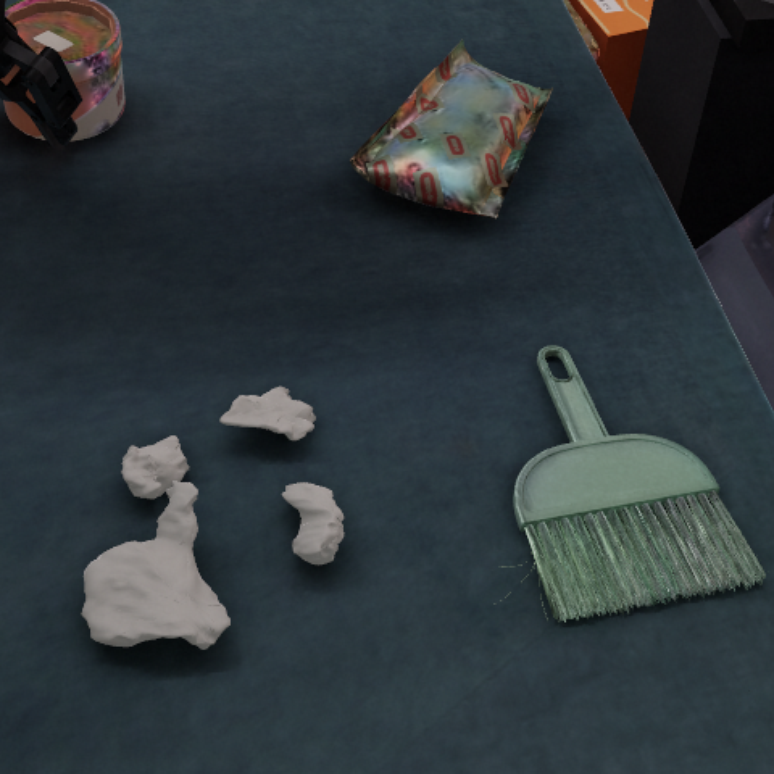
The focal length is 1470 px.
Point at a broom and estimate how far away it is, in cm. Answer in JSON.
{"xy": [582, 487], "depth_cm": 82.6}
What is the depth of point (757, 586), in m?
0.799
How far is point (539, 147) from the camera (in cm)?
105.0
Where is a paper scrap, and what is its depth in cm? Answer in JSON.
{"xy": [165, 571], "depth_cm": 73.8}
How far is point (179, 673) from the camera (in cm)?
73.2
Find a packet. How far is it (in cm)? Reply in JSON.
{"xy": [474, 157], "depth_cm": 98.3}
